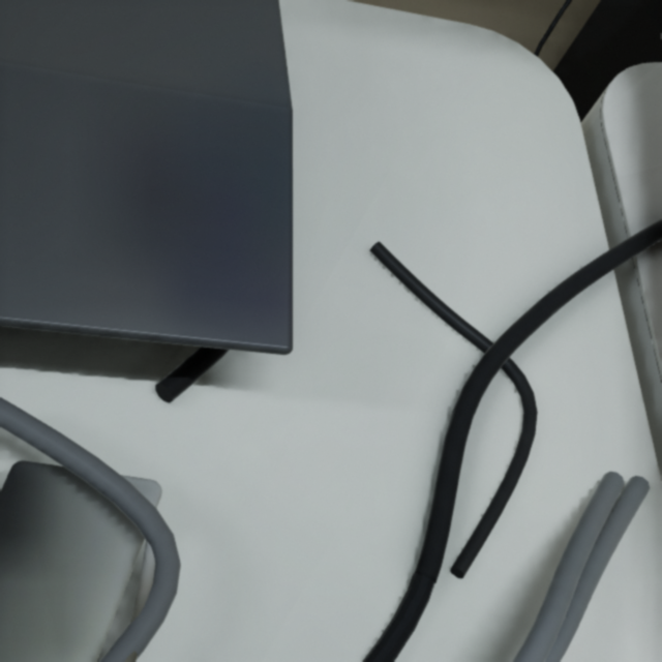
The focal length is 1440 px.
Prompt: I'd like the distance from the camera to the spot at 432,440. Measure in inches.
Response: 15.2 in

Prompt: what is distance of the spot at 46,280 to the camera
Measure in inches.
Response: 12.7 in

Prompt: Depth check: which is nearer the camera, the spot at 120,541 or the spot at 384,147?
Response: The spot at 120,541

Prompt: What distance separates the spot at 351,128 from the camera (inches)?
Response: 17.3 in

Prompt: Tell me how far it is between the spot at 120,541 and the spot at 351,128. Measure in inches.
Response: 6.4 in

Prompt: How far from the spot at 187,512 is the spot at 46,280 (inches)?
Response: 2.7 in

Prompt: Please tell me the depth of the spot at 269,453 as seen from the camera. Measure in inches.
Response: 14.5 in

